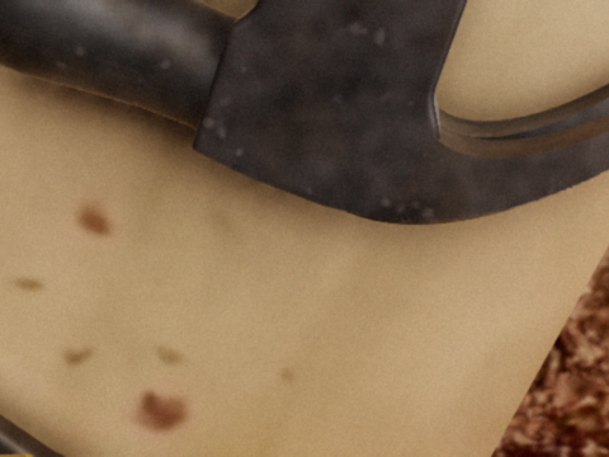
If I'm looking through this camera, how far away is the surface at [345, 391]? Round it. Reply in plain English.
Approximately 0.20 m.
In this picture, how far from the camera is the surface at [372, 95]? Round it. Reply in plain English.
It's roughly 0.15 m from the lens.
For this image, is the camera closer to the surface at [286, 439] or not, when compared with the surface at [503, 84]? Return a boolean.
False
how far away is the surface at [591, 119] from the camera in this shot
Round it. Reply in plain English.
Roughly 0.16 m from the viewpoint.
What's the distance from my viewpoint to the surface at [366, 345]? Round it. Reply in plain English.
Close to 0.20 m.
Along the viewing direction, how far away is the surface at [520, 394]? Round it. Reply in plain English.
Approximately 0.20 m.
how far apart the surface at [372, 95] and the surface at [345, 391]
Round it. Reply in plain English.
Approximately 0.08 m.
